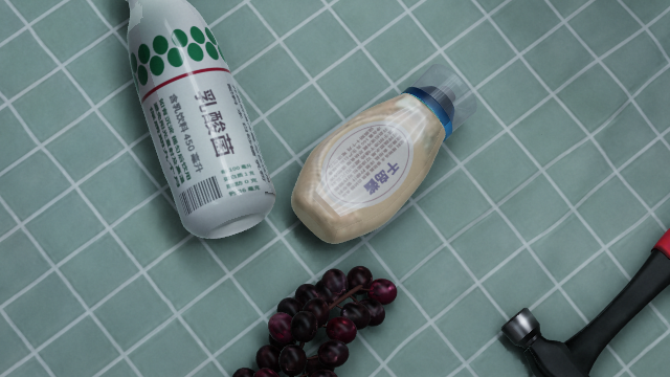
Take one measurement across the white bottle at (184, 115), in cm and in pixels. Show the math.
Physical size ≈ 6.8 cm
Edge pixels: (148, 128), (240, 96)
Apparent size = √((240 − 148)² + (128 − 96)²) = 97 px
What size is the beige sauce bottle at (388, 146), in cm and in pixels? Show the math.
Physical size ≈ 13.1 cm
Edge pixels: (307, 227), (435, 100)
Apparent size = √((435 − 307)² + (227 − 100)²) = 180 px
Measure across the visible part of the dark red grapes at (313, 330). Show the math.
Physical size ≈ 6.4 cm
Edge pixels: (279, 302), (347, 358)
Apparent size = √((347 − 279)² + (358 − 302)²) = 88 px
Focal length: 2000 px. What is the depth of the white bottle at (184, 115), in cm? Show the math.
Depth = focal length × physical size / apparent size = 2000 × 6.8 / 97 = 140.2 cm
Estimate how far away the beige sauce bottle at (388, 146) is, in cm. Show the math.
Depth = focal length × physical size / apparent size = 2000 × 13.1 / 180 = 145.6 cm
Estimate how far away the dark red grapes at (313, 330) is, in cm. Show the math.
Depth = focal length × physical size / apparent size = 2000 × 6.4 / 88 = 145.5 cm
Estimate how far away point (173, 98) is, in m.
1.381
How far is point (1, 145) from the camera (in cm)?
140.9
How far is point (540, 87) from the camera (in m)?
1.511
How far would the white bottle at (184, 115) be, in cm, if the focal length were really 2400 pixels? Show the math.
Depth = focal length × physical size / apparent size = 2400 × 6.8 / 97 = 168.2 cm
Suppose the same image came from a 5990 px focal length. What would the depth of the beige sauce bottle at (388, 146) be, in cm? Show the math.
Depth = focal length × physical size / apparent size = 5990 × 13.1 / 180 = 435.9 cm
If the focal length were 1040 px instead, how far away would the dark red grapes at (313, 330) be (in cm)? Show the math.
Depth = focal length × physical size / apparent size = 1040 × 6.4 / 88 = 75.6 cm
